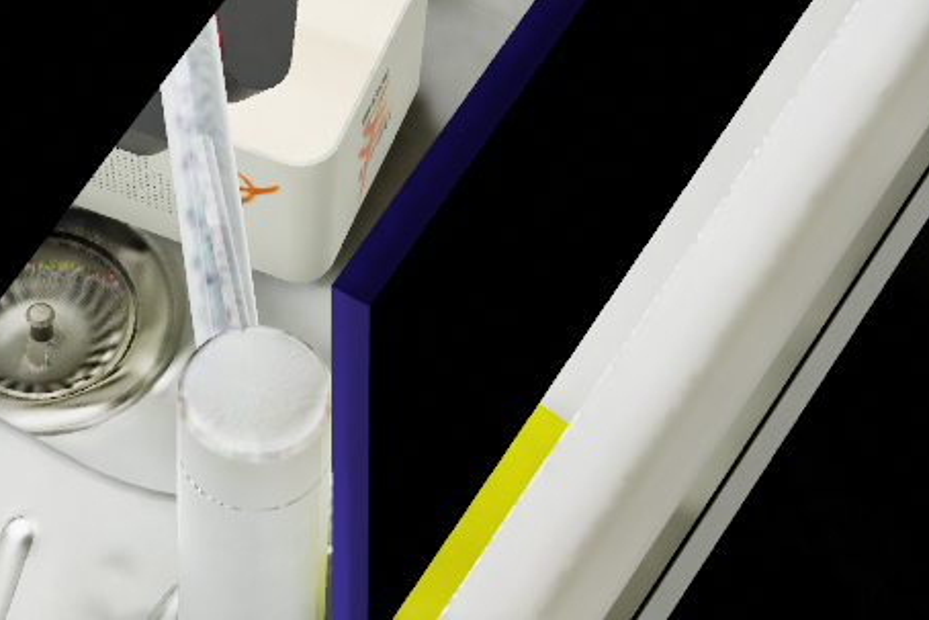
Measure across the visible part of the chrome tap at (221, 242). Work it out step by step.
Actual size: about 7.0 cm
Edges: (200, 136), (241, 335)
Apparent size = sqrt((241 - 200)^2 + (335 - 136)^2) = 203 px
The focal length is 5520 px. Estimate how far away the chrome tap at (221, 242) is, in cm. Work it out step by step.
Depth = focal length * actual size / apparent size = 5520 * 7.0 / 203 = 190.3 cm
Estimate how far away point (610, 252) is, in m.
1.670
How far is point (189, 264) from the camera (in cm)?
188.2
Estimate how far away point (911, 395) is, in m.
2.466
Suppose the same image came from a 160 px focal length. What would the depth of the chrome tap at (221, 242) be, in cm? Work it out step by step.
Depth = focal length * actual size / apparent size = 160 * 7.0 / 203 = 5.5 cm
